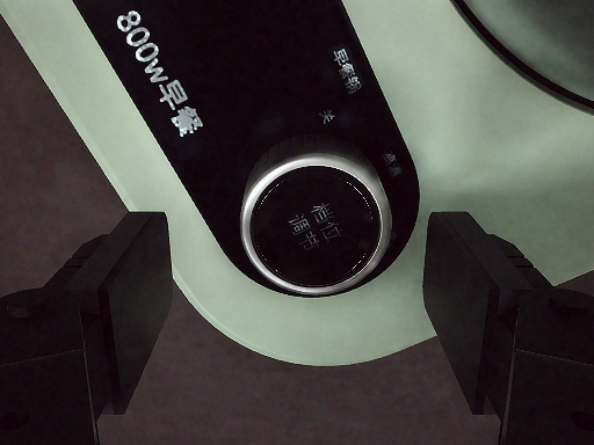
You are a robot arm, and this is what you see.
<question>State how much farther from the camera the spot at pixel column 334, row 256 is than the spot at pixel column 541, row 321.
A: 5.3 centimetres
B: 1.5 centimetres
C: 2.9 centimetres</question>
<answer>A</answer>
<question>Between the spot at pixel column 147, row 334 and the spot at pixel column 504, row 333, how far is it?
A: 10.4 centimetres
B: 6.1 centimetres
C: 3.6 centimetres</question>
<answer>B</answer>
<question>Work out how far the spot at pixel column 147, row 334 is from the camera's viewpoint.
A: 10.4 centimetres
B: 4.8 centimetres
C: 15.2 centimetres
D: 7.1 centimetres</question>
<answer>A</answer>
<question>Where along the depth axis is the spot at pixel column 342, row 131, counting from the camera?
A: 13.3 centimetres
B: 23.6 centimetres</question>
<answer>A</answer>
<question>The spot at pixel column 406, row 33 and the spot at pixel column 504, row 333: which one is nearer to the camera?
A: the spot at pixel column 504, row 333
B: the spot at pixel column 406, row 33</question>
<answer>A</answer>
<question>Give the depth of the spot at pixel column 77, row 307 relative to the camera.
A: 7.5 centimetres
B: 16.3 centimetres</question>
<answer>A</answer>
